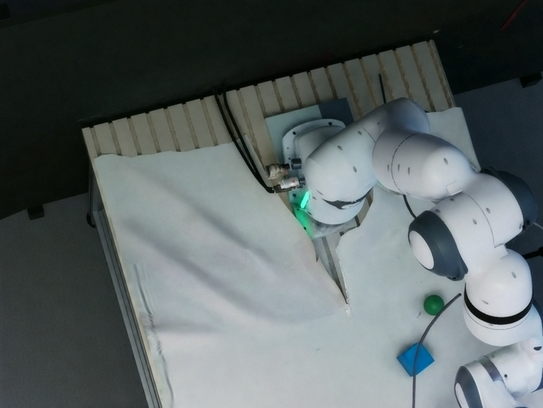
(1) camera-to-pixel <32, 5> minus camera-to-pixel <243, 29>, in metres? Leave out the unit.
Solution: 1.07
(2) Depth of pixel <28, 104> from the viewer, in metres? Leave out the unit.
Solution: 2.42
(3) i need the depth for pixel <241, 274>
I need it in metres. Leave out the unit.
Solution: 2.59
(4) If you measured straight from pixel <32, 5> to pixel <243, 213> with a ruler, what would you get, in metres? Leave out the unit.
Solution: 1.15
(5) I need to know: is pixel <66, 377> over 5 m from the camera? Yes or no?
Solution: No.
(6) Is pixel <243, 213> less than 1 m out from the lens? Yes or no?
Solution: No.
(7) Let me know the depth of pixel <333, 273>. I need it in metres. Leave out the unit.
Solution: 2.64
